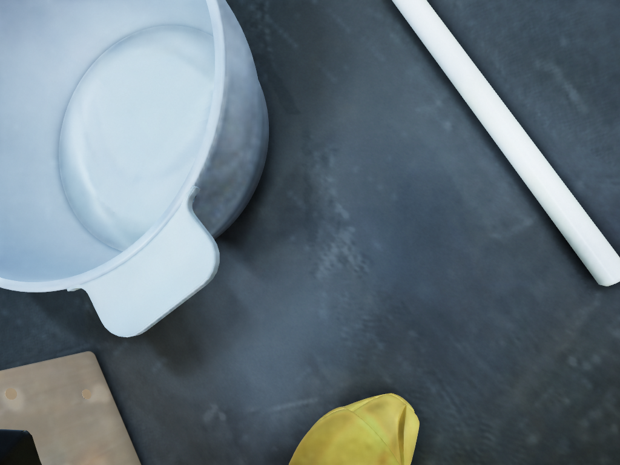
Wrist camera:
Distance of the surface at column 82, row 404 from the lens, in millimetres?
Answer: 167 mm from the camera.
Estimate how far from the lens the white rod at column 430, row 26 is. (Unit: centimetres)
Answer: The depth is 15.0 cm.
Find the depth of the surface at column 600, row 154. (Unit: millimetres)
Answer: It's about 141 mm away.
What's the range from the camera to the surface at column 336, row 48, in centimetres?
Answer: I'd estimate 16.9 cm.
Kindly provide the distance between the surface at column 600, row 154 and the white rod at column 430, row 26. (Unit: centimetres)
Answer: I get 6.8 cm.
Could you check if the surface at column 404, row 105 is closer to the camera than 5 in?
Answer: Nope
